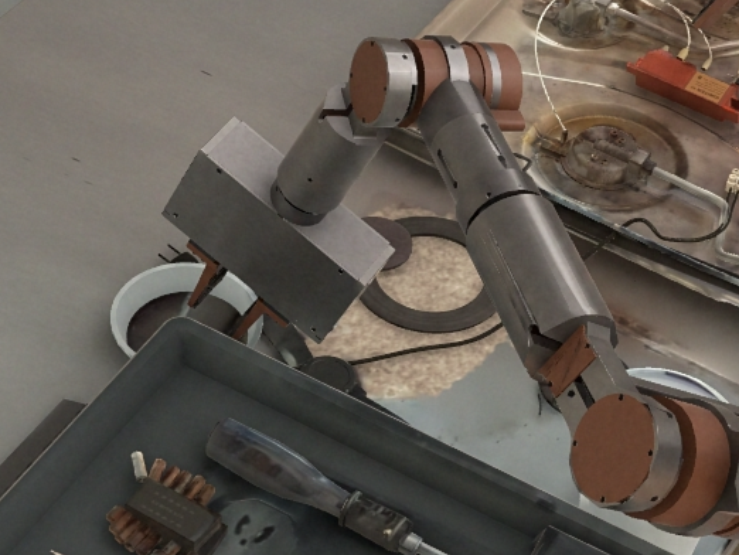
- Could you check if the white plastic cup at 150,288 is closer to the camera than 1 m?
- no
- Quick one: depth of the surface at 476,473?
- Close to 1.48 m.
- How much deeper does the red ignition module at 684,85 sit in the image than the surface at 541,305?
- Around 0.59 m deeper.
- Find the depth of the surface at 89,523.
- Somewhere near 1.46 m.
